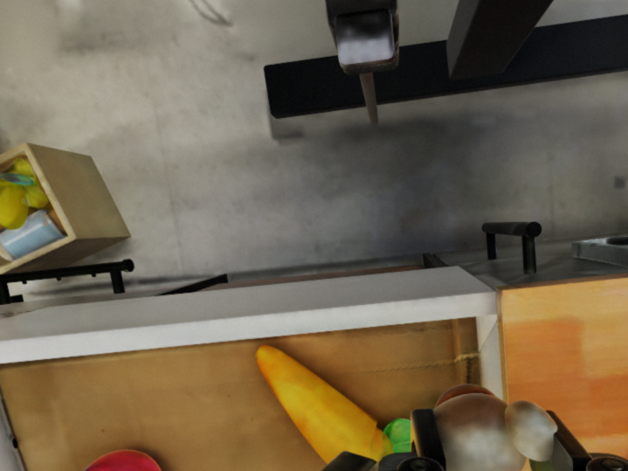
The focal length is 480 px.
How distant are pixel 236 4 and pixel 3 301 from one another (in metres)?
0.54

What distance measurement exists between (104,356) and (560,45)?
0.68 metres

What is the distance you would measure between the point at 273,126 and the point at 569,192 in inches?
18.62

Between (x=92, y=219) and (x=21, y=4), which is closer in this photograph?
(x=92, y=219)

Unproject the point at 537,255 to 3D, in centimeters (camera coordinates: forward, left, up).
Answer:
(48.7, -24.2, -2.2)

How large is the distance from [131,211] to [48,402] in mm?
513

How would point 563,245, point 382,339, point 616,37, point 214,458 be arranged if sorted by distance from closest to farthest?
point 382,339
point 214,458
point 563,245
point 616,37

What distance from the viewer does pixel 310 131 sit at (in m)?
0.78

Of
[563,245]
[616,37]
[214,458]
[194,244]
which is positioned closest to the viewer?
[214,458]

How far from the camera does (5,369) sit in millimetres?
343

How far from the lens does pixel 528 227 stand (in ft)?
1.14

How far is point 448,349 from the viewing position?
306 millimetres

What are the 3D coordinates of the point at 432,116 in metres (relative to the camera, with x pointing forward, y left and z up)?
(0.745, -0.187, 0.178)

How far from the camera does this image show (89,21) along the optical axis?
830mm

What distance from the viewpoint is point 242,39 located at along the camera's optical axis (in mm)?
792

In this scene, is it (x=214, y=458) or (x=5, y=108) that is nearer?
(x=214, y=458)

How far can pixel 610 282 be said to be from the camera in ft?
0.66

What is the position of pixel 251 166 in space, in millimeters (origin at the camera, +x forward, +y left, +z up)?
(794, 91, 102)

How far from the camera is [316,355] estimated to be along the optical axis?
0.32 m

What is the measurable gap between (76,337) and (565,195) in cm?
69.5

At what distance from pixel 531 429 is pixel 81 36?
884 mm

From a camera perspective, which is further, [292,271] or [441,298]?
[292,271]

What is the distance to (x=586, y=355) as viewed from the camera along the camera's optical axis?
20.3cm
